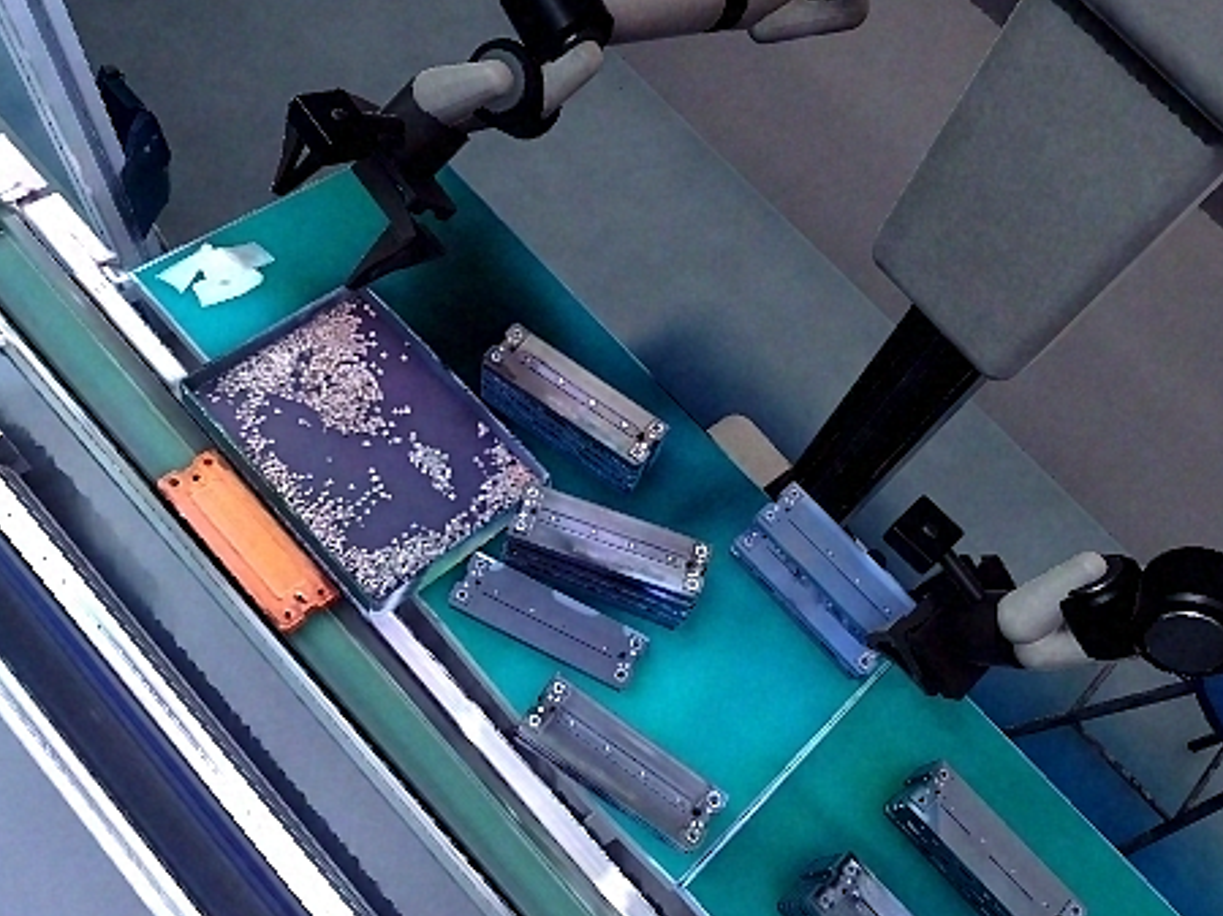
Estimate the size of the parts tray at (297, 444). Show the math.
Actual span ≈ 27.4 cm
Edge pixels: (269, 327), (468, 554)
Span in pixels = √((468 − 269)² + (554 − 327)²) = 302 px
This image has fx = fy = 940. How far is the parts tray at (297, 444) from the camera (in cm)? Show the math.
Distance = focal length × actual span ÷ span in pixels = 940 × 27.4 ÷ 302 = 85.3 cm
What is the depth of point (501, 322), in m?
0.91
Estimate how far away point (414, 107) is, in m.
0.67
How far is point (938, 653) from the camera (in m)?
0.69
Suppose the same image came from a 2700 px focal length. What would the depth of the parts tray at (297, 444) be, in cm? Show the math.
Distance = focal length × actual span ÷ span in pixels = 2700 × 27.4 ÷ 302 = 245.0 cm
